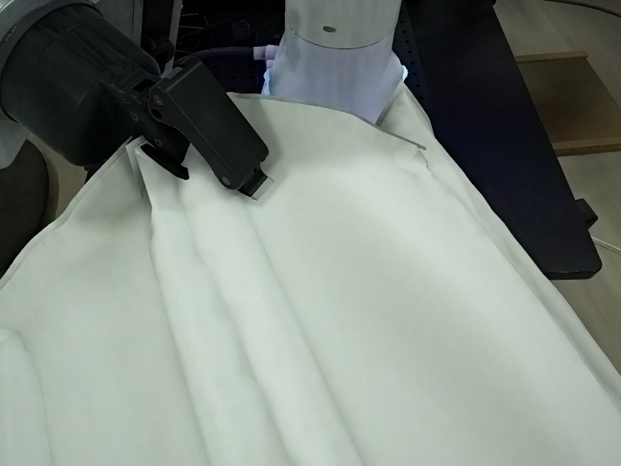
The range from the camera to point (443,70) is 73.8 centimeters.
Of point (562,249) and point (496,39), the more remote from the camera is point (496,39).
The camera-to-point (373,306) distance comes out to 22.4 centimeters.
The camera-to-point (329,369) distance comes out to 20.4 centimeters.
